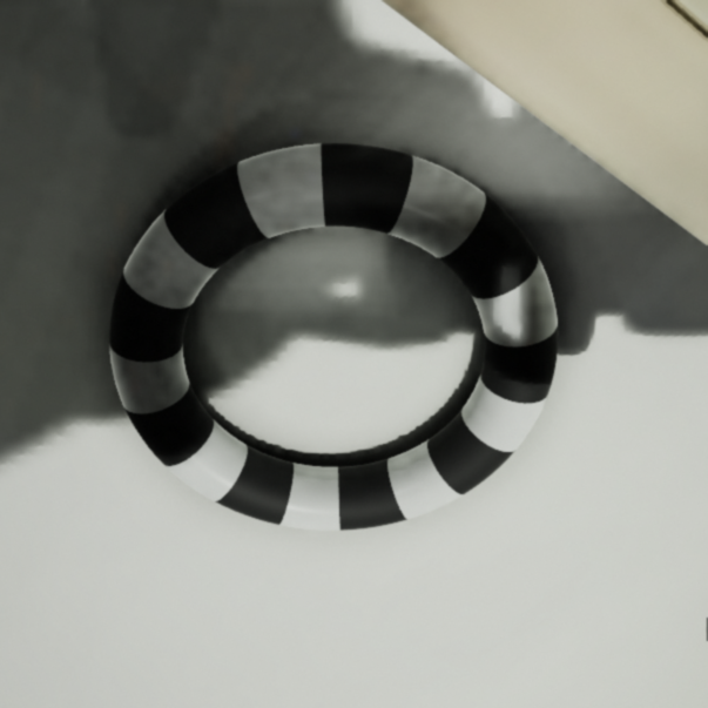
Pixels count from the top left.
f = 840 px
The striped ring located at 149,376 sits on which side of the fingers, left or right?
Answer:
left
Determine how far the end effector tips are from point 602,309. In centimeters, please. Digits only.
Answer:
5.2
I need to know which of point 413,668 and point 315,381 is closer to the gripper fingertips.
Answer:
point 315,381
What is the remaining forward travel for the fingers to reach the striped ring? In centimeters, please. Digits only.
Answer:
2.7
